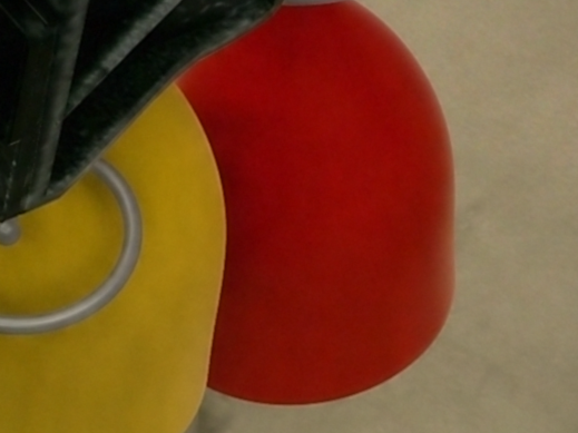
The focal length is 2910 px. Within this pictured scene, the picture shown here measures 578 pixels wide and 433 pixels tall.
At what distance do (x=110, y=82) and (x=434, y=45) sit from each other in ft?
1.548

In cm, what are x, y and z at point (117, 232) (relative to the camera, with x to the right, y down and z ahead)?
(-3.7, 0.3, 63.2)

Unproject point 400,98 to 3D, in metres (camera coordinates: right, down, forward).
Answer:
(0.027, -0.029, 0.708)

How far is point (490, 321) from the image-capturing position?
96.9 centimetres

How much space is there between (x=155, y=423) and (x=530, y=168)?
1.117ft

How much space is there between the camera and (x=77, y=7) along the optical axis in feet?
1.617

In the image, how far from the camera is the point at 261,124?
697 mm

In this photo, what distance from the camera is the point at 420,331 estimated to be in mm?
756

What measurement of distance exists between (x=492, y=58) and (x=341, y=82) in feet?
1.064

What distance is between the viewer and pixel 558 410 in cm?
95.6

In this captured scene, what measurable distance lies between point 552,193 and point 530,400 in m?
0.077

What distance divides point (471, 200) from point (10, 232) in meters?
0.403

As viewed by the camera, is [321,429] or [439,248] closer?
[439,248]

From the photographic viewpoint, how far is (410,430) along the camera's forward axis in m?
0.951

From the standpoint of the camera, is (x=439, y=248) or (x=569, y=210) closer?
(x=439, y=248)

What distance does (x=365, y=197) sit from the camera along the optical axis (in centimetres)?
70.6

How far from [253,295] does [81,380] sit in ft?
0.265

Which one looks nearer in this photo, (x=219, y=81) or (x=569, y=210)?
(x=219, y=81)

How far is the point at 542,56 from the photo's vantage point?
3.327 feet

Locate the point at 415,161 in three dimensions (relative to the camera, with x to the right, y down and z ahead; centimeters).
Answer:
(3.1, -1.3, 71.4)

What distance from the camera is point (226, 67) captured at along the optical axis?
70.2cm
